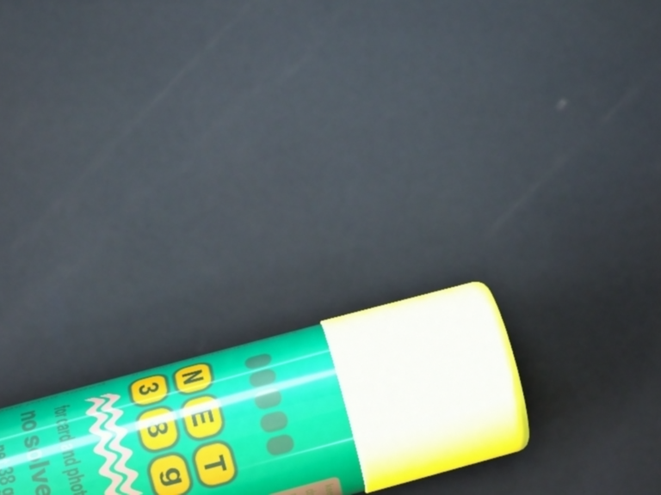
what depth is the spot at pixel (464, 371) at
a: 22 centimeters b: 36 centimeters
b
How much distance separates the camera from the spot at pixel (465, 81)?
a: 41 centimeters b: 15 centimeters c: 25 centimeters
a
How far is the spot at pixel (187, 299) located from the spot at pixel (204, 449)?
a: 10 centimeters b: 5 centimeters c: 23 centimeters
b
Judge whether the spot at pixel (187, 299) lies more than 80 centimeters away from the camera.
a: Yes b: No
b
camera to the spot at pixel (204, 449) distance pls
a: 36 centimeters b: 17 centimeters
a
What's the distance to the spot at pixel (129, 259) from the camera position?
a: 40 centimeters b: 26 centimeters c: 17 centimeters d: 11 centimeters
a
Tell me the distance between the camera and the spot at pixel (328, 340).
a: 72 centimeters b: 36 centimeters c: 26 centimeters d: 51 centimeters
b
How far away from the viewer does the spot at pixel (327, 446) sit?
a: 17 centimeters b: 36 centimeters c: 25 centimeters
b
